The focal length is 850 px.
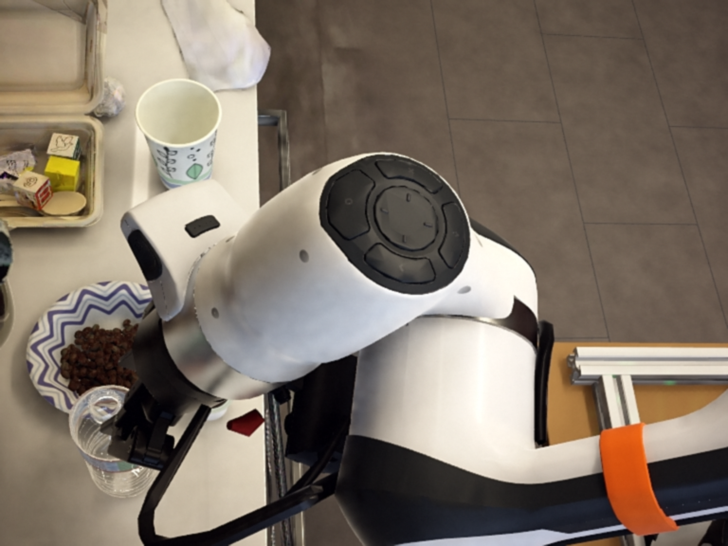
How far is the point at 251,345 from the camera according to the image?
1.414 feet

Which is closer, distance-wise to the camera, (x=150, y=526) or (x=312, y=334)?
(x=312, y=334)

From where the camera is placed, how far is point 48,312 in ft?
2.806

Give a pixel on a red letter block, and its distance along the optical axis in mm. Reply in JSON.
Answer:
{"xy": [36, 185], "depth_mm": 906}

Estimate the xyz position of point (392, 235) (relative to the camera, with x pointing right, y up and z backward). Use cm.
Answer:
(1.2, 1.6, -36.8)

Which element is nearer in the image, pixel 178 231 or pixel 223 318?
pixel 223 318

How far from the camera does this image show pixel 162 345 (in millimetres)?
495

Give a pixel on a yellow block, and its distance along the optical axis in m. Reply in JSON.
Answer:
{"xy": [61, 172], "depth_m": 0.914}

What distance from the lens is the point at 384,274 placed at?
1.186 feet

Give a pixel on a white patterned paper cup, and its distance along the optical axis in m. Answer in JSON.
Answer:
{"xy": [193, 122], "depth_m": 0.963}

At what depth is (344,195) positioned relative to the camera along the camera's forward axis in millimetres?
369

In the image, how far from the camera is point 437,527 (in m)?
0.386

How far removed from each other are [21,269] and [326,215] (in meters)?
0.644

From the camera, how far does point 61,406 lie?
0.812m

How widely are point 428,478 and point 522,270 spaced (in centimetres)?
12.9

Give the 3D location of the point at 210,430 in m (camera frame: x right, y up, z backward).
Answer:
(-0.154, -0.159, -0.859)

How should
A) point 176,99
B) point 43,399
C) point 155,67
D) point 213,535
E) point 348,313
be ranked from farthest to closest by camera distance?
point 155,67
point 176,99
point 43,399
point 213,535
point 348,313

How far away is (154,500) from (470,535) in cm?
18.2

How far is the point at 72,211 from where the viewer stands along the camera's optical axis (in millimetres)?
921

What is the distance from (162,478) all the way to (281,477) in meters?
0.908
